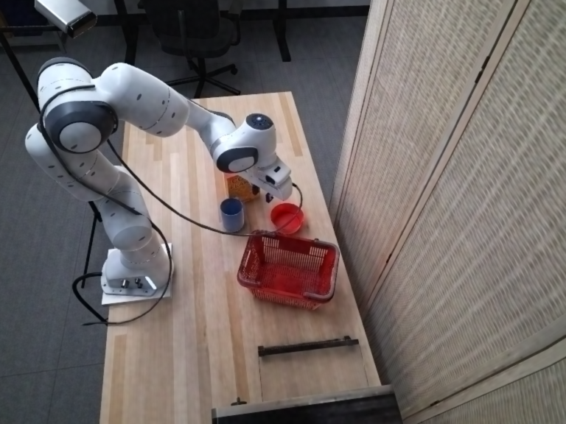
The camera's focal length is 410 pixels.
**So how far away from us is the red basket at x=290, y=294 in this picture? Answer in a sentence.**
The red basket at x=290, y=294 is at a depth of 115 cm.

**So how far away from us is the blue cup at x=233, y=217 in this picture? Answer in a sentence.**
The blue cup at x=233, y=217 is at a depth of 136 cm.

**So how far away from us is the spot at pixel x=258, y=360 in this picture? Answer in a sentence.**
The spot at pixel x=258, y=360 is at a depth of 117 cm.

